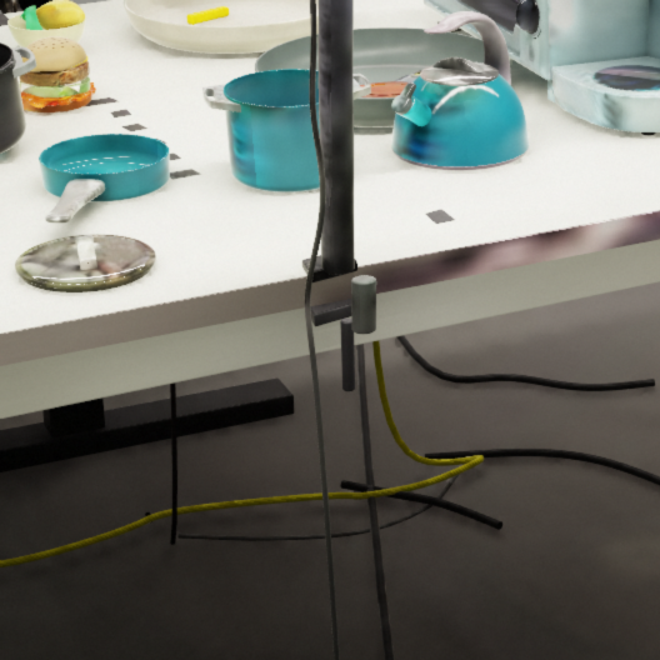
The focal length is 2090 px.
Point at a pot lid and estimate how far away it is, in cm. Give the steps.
Position in the image: (98, 268)
Opposite edges: (15, 267), (156, 259)
Span in the image = √((156 − 15)² + (267 − 259)²) = 141 px
Physical span ≈ 11.0 cm
Depth = focal length × physical span / span in the image = 2090 × 11.0 / 141 = 163.0 cm
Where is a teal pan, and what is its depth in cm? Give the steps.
Position in the image: (96, 160)
Opposite edges: (45, 188), (167, 146)
Span in the image = √((167 − 45)² + (188 − 146)²) = 129 px
Physical span ≈ 11.8 cm
Depth = focal length × physical span / span in the image = 2090 × 11.8 / 129 = 191.2 cm
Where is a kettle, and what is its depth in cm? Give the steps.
Position in the image: (441, 70)
Opposite edges: (421, 71), (498, 71)
Span in the image = 498 − 421 = 77 px
Physical span ≈ 7.0 cm
Depth = focal length × physical span / span in the image = 2090 × 7.0 / 77 = 190.0 cm
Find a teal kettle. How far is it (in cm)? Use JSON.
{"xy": [441, 138], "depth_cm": 186.9}
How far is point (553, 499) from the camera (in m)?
2.93
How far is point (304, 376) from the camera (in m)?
3.31
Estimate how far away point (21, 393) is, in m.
1.59
